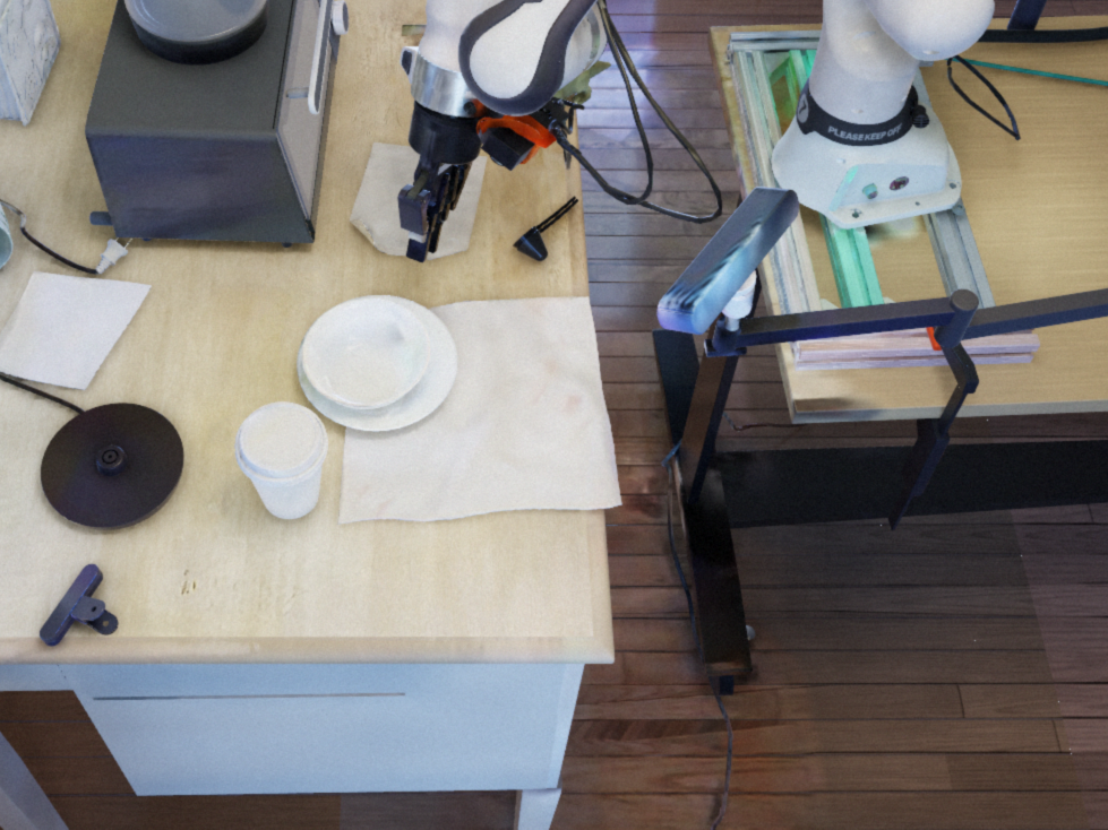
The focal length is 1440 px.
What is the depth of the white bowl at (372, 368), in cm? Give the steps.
True size ≈ 13.6 cm
Edge pixels: (302, 353), (429, 353)
Apparent size = 429 - 302 = 127 px
Distance = focal length × true size / apparent size = 1440 × 13.6 / 127 = 154.2 cm
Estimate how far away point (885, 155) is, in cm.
165.7
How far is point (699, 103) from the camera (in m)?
3.078
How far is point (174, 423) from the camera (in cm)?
154.4
